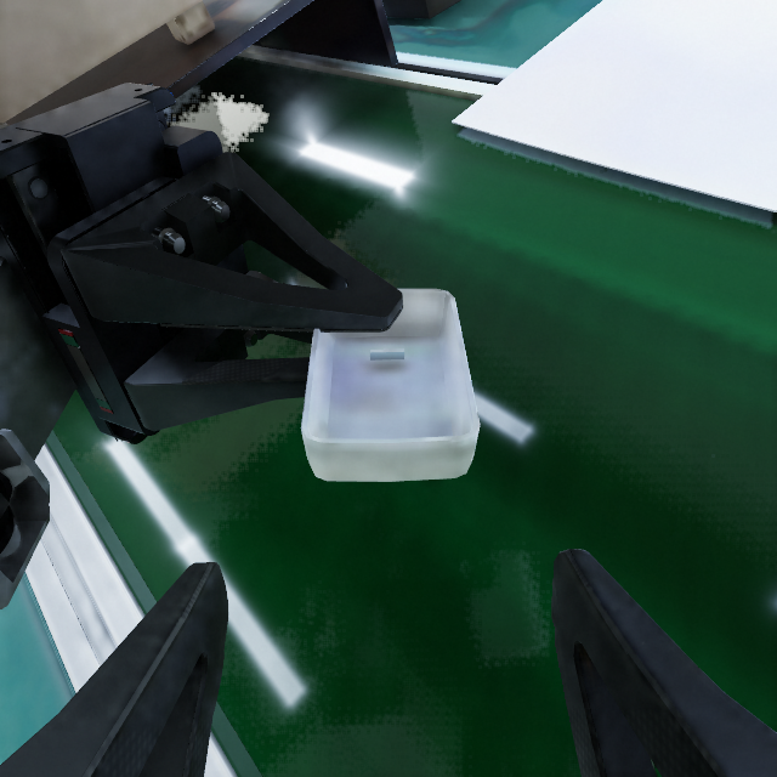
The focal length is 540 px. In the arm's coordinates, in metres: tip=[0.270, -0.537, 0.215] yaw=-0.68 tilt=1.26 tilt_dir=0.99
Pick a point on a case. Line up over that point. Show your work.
Case: pixel (383, 379)
Spot straight below the gripper: (488, 675)
Gap right in the image: about -0.004 m
Gap up in the image: about 0.059 m
Image right, in the arm's axes = (cos(yaw), sin(yaw)) = (cos(-0.68), sin(-0.68)) = (0.778, -0.629)
Image up, in the arm's axes = (-sin(yaw), cos(yaw)) = (0.629, 0.778)
Move = gap right * image right + gap up * image up = -0.004 * (0.778, -0.629) + 0.059 * (0.629, 0.778) = (0.034, 0.048) m
Goal = tip + move = (0.270, -0.537) + (0.034, 0.048) = (0.304, -0.489) m
Distance to move = sqrt(0.034^2 + 0.048^2) = 0.059 m
Already lined up (within 0.02 m)? 0.059 >= 0.02, so no
